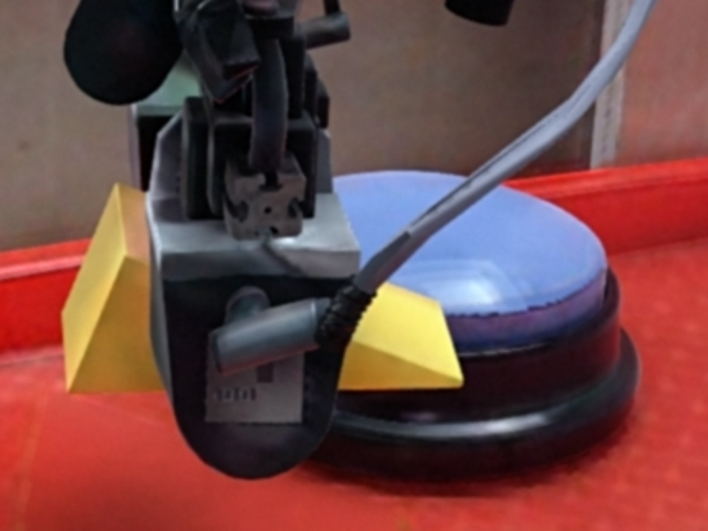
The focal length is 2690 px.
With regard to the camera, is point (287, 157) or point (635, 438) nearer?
point (287, 157)

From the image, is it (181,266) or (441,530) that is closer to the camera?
(181,266)

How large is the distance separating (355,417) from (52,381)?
69 millimetres

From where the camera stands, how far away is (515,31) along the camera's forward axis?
0.642 m

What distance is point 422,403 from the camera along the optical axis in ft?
1.640

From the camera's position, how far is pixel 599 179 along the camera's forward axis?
2.013ft

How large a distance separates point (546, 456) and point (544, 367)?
1.7cm

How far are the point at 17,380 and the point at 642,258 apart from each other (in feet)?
0.510

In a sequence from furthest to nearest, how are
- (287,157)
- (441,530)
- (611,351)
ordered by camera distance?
1. (611,351)
2. (441,530)
3. (287,157)

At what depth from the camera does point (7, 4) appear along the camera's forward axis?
58.0 cm

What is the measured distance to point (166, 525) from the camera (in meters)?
0.485

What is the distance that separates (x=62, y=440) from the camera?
0.512m

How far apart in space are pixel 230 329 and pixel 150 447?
0.442 ft

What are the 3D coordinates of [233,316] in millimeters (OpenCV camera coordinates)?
(-17, 7, 386)

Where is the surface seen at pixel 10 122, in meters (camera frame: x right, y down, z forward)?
(-0.076, -0.031, 0.591)

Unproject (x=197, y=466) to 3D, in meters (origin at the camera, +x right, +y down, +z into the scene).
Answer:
(-0.029, 0.038, 0.506)

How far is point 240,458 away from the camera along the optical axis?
406 mm

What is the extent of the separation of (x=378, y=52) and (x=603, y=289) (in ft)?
0.407

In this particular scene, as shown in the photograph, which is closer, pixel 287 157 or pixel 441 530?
pixel 287 157

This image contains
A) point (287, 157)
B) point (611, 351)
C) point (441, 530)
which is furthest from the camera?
point (611, 351)

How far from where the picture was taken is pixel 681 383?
0.553 m

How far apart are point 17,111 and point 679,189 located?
152mm

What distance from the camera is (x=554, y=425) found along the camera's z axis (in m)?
0.506
